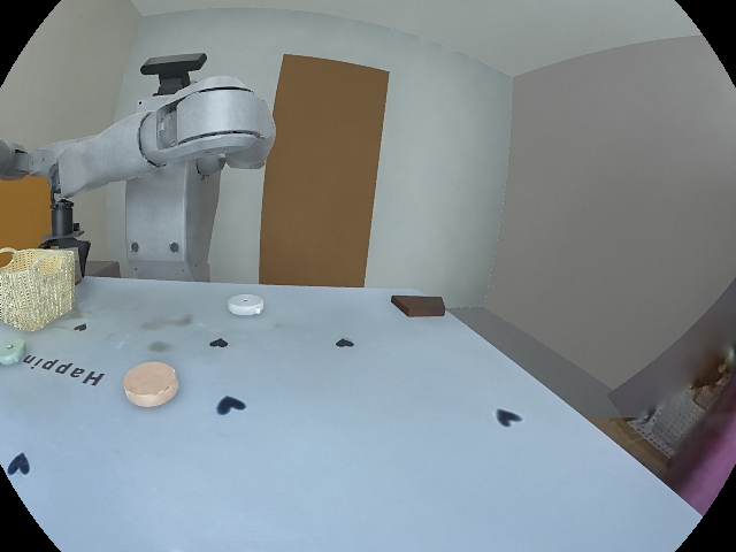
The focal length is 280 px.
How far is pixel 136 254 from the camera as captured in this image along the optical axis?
21.86 inches

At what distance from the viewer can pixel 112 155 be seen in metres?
0.274

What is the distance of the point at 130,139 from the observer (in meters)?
0.270

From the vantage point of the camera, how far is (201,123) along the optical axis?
0.265m

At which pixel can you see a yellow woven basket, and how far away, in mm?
(61, 286), 247 mm

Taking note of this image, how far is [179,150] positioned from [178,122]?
0.037 metres

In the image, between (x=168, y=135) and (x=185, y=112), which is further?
(x=168, y=135)

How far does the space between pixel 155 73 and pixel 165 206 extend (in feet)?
1.159

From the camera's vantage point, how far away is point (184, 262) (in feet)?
1.997

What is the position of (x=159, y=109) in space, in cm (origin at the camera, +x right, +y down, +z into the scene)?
(-28.8, -22.9, 27.0)

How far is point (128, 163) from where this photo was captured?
11.43 inches

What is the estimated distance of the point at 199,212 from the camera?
2.263 feet

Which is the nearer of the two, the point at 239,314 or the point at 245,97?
the point at 245,97

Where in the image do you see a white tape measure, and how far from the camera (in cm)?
(246, 308), 39.3 cm

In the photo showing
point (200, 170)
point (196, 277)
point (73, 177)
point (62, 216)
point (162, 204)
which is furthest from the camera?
point (196, 277)

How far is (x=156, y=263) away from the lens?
0.588 metres

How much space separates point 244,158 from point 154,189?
0.301m

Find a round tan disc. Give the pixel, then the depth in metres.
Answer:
(147,383), 0.191 metres

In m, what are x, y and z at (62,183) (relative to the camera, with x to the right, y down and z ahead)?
(-0.575, -0.174, 0.290)

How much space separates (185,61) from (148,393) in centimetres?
70.2
